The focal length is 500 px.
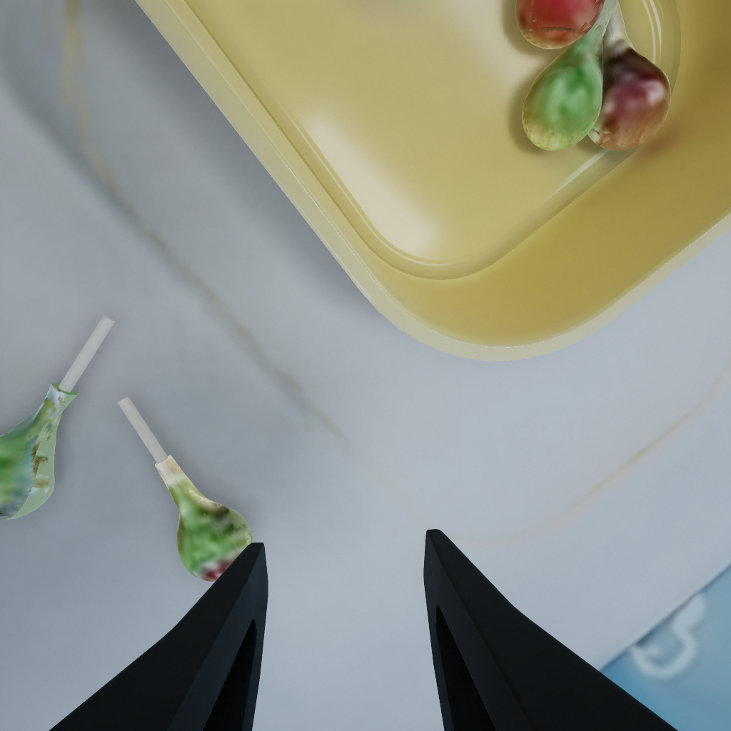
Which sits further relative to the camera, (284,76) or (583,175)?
(583,175)

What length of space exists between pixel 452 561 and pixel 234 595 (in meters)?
0.04

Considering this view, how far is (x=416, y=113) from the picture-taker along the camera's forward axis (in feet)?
0.57

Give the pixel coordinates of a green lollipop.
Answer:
[566, 100]

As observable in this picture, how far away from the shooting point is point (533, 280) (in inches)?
6.52

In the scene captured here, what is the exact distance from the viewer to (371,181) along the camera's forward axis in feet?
0.58

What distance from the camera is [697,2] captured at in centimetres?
16.9

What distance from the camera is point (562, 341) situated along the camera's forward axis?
0.14 metres

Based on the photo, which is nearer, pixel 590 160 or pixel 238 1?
pixel 238 1

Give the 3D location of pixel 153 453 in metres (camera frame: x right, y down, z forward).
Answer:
(-0.080, 0.033, 0.188)

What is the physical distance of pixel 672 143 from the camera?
0.17 meters

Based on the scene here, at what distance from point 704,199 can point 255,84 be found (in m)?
0.14

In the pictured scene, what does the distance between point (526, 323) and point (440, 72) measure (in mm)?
95

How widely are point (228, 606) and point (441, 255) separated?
0.15m

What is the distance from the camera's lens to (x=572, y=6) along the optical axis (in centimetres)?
15.1

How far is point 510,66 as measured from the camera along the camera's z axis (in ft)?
0.57

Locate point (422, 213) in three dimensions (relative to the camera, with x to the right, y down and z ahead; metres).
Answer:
(0.021, -0.056, 0.184)
